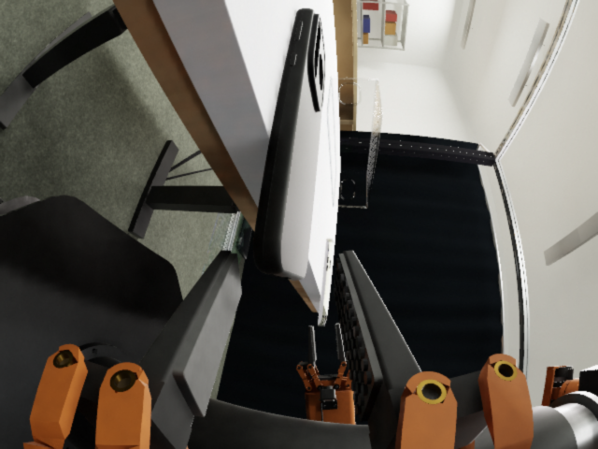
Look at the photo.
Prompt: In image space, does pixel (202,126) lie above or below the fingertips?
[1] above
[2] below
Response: [1]

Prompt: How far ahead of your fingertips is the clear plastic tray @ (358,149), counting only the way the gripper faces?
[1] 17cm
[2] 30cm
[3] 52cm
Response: [2]

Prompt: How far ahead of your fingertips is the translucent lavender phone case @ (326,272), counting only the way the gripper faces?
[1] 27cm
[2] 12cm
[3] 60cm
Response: [1]

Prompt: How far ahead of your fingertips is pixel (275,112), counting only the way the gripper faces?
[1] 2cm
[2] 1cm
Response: [1]

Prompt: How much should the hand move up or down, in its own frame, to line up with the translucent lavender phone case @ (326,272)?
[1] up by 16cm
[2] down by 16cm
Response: [2]

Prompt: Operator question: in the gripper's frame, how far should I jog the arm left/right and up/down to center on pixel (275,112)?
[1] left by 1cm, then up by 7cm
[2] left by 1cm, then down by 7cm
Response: [1]

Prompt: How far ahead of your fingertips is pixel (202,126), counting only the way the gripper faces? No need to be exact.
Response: 2cm

